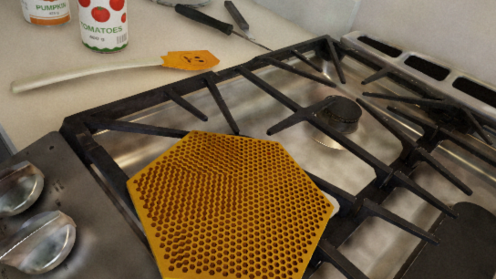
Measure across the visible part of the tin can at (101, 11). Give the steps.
Actual size ~ 7.2 cm
Edge pixels: (78, 12), (126, 10)
Size in the image = sqrt((126 - 78)**2 + (12 - 10)**2) = 48 px
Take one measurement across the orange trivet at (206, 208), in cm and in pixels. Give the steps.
Actual size ~ 17.9 cm
Edge pixels: (132, 201), (328, 220)
Size in the image = sqrt((328 - 132)**2 + (220 - 201)**2) = 197 px
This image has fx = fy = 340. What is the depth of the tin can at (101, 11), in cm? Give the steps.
Depth = focal length * actual size / size in the image = 340 * 7.2 / 48 = 51.0 cm
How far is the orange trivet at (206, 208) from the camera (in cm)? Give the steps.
Depth = focal length * actual size / size in the image = 340 * 17.9 / 197 = 30.9 cm
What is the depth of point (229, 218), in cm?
30.2
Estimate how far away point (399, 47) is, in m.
0.639
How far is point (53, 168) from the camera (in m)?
0.342
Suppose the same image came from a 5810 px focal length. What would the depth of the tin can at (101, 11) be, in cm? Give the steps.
Depth = focal length * actual size / size in the image = 5810 * 7.2 / 48 = 871.5 cm
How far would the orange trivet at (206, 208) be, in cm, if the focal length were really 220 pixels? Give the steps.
Depth = focal length * actual size / size in the image = 220 * 17.9 / 197 = 20.0 cm
